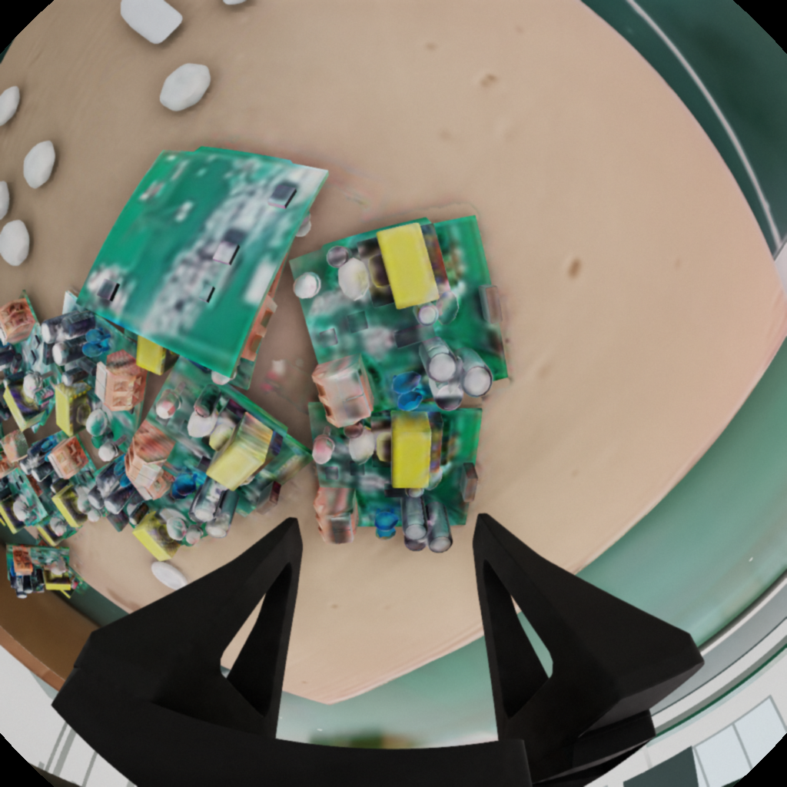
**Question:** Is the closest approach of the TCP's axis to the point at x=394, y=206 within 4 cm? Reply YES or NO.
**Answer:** NO

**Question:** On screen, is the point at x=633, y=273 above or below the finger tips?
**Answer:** above

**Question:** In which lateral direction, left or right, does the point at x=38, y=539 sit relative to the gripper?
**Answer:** left

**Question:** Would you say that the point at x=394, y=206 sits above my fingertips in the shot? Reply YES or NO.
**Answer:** YES

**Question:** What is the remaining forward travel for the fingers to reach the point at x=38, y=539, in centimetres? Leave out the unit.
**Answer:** 1.0

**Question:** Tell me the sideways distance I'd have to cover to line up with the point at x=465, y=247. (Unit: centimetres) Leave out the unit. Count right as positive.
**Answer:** 2.0

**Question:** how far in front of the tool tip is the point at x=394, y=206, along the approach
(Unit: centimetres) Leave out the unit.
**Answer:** 0.9

